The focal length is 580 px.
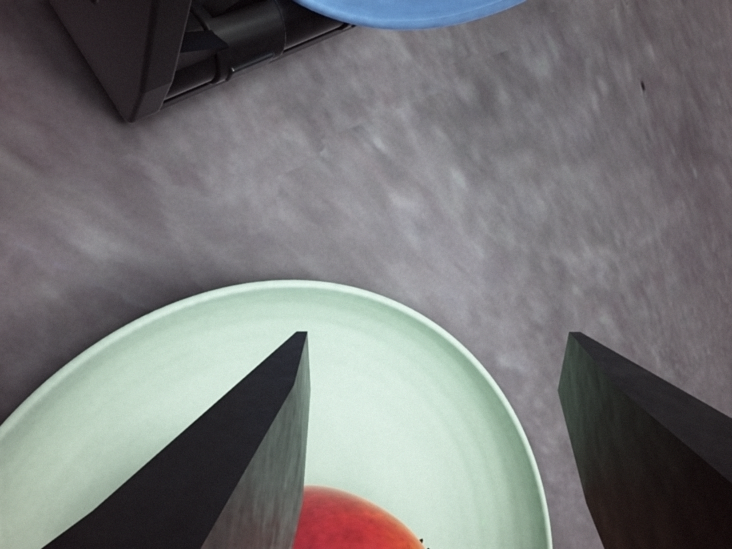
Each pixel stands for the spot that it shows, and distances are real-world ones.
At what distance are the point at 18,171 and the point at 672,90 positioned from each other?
34.3 cm

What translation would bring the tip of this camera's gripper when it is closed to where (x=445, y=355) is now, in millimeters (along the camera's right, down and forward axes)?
(20, 17, 135)

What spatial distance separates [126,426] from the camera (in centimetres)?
17.7

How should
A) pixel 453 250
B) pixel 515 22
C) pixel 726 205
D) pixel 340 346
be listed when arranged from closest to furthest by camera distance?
1. pixel 340 346
2. pixel 453 250
3. pixel 515 22
4. pixel 726 205

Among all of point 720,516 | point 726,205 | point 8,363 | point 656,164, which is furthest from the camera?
point 726,205

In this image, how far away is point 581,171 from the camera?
300 millimetres

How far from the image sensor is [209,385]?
190 millimetres

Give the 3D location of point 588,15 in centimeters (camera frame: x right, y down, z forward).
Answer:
(12.1, -14.1, 31.7)

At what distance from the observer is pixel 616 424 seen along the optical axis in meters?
0.064

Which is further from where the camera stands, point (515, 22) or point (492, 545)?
point (515, 22)

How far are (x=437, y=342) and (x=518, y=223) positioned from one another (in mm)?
91

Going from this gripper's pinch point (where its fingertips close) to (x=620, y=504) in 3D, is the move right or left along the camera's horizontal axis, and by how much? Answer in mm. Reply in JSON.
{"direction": "right", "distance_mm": 18}

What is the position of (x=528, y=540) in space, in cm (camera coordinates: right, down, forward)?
(6.3, 10.3, 22.4)

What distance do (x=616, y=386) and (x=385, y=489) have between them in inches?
6.67

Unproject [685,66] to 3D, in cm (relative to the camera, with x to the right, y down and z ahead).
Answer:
(19.6, -12.7, 35.6)

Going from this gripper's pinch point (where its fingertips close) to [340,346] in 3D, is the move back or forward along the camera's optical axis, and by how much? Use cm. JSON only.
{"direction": "forward", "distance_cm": 12.9}

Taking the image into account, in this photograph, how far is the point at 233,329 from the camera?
18.9 centimetres

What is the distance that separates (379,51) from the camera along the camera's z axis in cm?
24.7

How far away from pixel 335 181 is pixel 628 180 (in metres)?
0.178

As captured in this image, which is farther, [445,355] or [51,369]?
[445,355]

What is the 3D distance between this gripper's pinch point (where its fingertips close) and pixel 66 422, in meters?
0.128

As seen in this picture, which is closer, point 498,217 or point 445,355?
point 445,355

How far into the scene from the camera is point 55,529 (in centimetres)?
16.5

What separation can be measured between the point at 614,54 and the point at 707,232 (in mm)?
119

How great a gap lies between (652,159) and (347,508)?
27.4cm

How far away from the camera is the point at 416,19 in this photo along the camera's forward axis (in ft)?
0.570

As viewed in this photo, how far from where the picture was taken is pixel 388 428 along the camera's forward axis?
8.70 inches
